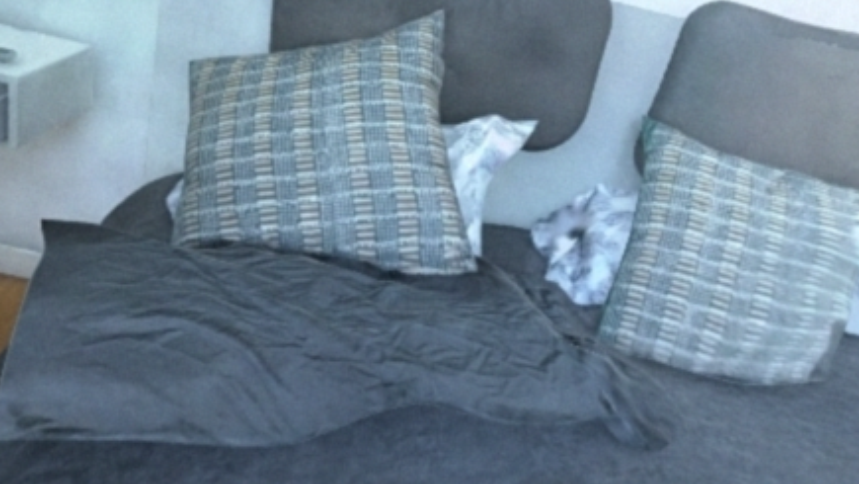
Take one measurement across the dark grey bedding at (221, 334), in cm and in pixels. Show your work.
Actual span ≈ 74.0 cm
Edge pixels: (14, 329), (598, 344)
Span in the image = √((598 - 14)² + (344 - 329)²) = 584 px
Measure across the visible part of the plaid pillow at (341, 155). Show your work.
Actual span ≈ 42.0 cm
Edge pixels: (183, 176), (445, 142)
Span in the image = √((445 - 183)² + (176 - 142)²) = 264 px
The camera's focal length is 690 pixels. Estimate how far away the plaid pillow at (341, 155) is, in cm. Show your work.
Distance = focal length × actual span / span in the image = 690 × 42.0 / 264 = 109.8 cm
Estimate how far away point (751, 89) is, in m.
1.33
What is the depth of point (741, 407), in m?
1.09
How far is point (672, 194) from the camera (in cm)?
124.0
